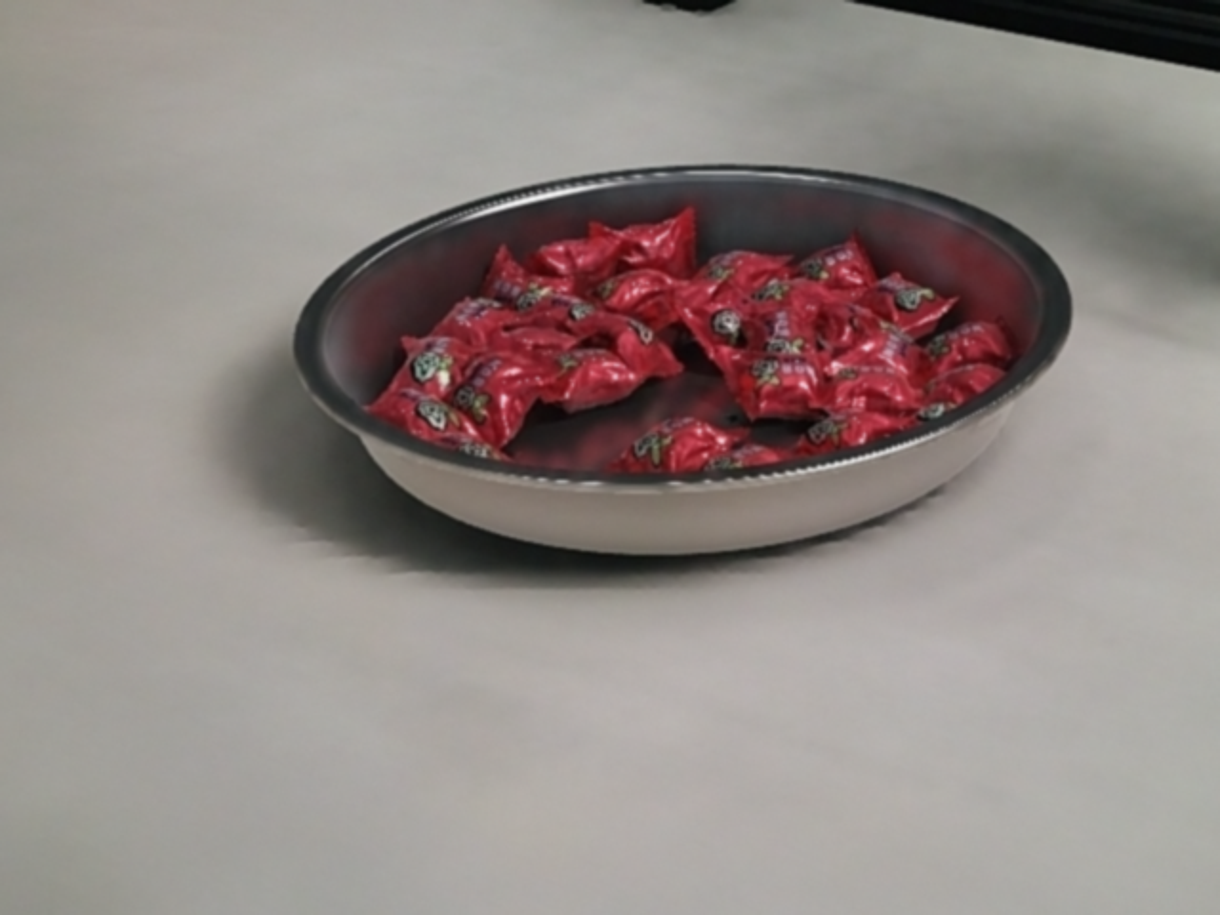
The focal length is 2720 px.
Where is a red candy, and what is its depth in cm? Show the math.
Location: (772, 380)
Edges: (772, 417), (774, 353)
Size in pixels = sqrt((774 - 772)^2 + (417 - 353)^2) = 64 px
Actual size: about 2.0 cm
Distance from the camera = focal length * actual size / size in pixels = 2720 * 2.0 / 64 = 85.0 cm
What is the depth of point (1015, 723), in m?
0.670
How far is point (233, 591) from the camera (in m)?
0.753
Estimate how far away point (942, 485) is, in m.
0.783
